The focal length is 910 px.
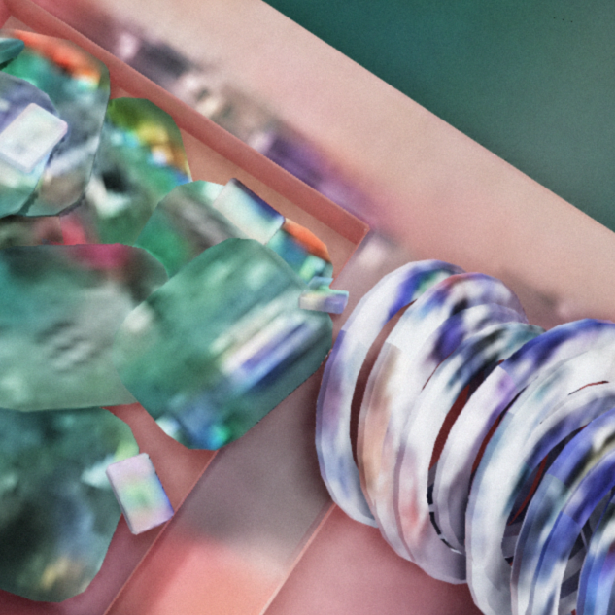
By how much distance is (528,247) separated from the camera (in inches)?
6.50

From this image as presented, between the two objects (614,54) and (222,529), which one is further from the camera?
(614,54)

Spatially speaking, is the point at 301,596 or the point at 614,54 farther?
the point at 614,54

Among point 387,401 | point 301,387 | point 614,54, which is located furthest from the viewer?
point 614,54

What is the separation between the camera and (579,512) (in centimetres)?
14.0

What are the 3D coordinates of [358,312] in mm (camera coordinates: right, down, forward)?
(8, 1, 141)

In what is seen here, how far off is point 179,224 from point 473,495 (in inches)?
2.93

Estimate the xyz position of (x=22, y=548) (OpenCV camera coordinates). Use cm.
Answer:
(-5.1, 4.3, 16.0)

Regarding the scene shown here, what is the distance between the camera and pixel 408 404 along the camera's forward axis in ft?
0.467

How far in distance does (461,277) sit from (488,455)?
0.096 ft

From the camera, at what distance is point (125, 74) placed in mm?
176

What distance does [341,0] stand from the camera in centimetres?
20.8

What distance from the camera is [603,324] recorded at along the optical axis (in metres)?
0.145

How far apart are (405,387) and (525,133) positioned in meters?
0.086

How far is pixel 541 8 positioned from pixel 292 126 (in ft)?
0.247

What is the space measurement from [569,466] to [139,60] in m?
0.105

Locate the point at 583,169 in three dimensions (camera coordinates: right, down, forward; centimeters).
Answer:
(6.0, -3.0, 20.1)

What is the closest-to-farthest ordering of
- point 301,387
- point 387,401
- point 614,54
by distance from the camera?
point 387,401
point 301,387
point 614,54

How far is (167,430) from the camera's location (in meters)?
0.156

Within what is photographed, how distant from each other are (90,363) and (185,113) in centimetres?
5.1

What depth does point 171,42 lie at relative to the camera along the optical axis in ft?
0.564

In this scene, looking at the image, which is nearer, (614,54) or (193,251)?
(193,251)

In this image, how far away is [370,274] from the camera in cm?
16.4
